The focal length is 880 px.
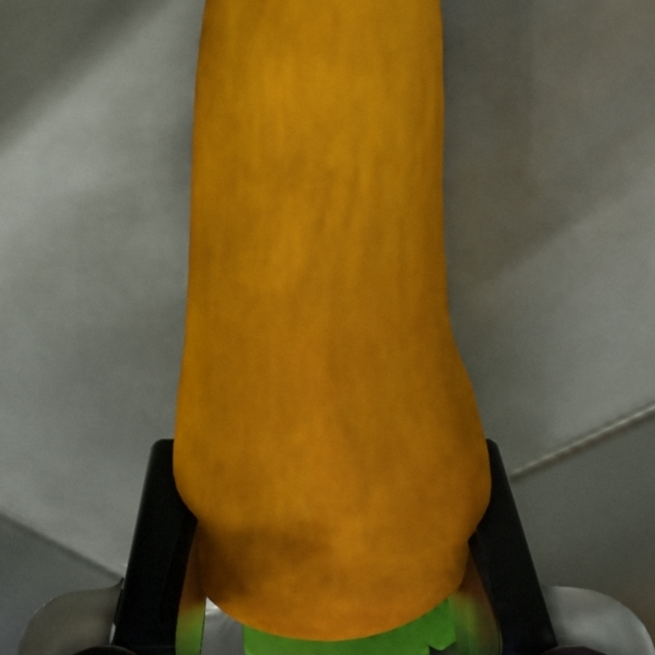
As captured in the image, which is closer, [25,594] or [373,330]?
[373,330]

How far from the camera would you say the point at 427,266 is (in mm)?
92

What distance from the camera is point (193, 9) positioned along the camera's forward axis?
12.4cm

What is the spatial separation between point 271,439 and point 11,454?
0.113 meters

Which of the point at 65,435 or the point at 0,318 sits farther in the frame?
the point at 65,435

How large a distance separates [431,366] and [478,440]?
17 mm

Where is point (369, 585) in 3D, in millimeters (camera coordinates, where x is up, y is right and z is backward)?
(-32, 5, -107)

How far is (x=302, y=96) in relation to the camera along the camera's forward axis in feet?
0.253

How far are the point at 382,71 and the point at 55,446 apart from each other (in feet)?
0.450

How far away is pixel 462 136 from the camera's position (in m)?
0.139

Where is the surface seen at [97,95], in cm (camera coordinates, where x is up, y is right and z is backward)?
(3.5, -3.5, -13.2)

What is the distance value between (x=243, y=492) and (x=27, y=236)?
72mm

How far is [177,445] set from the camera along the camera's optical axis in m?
0.113

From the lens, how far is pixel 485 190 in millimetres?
146

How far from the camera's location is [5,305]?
160 millimetres

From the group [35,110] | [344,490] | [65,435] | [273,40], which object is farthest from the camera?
[65,435]

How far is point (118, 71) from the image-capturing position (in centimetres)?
13.0

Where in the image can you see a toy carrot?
[347,309]
